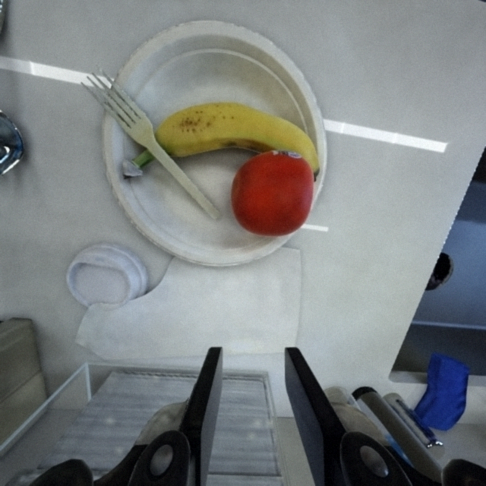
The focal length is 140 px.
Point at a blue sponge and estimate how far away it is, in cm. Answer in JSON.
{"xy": [452, 383], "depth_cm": 24.1}
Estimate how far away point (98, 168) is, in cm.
16.2
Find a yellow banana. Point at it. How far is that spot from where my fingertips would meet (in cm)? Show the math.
Where the fingertips would meet: pixel (253, 362), depth ≈ 7.7 cm
Yellow banana: pixel (265, 137), depth ≈ 13.1 cm
Forward = object depth − fingertip depth = 13.1 − 7.7 = 5.4 cm
Right of the fingertips ≈ 1.5 cm
Down from the fingertips ≈ -16.2 cm
Total distance = √(forward² + right² + down²) = √(5.4² + 1.5² + (-16.2)²) = 17.1 cm
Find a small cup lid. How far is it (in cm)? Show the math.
Pixel: (127, 275)
Edge pixels: (90, 246), (121, 306)
Span in pixels = √((121 − 90)² + (306 − 246)²) = 68 px
True span ≈ 8.1 cm
Distance from the camera = focal length × true span ÷ span in pixels = 140 × 8.1 ÷ 68 = 16.7 cm
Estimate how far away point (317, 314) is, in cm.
21.4
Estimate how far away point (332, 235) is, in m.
0.19
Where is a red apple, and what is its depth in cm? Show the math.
Pixel: (274, 199)
Edge pixels: (272, 150), (272, 236)
Span in pixels = 236 − 150 = 86 px
True span ≈ 7.0 cm
Distance from the camera = focal length × true span ÷ span in pixels = 140 × 7.0 ÷ 86 = 11.4 cm
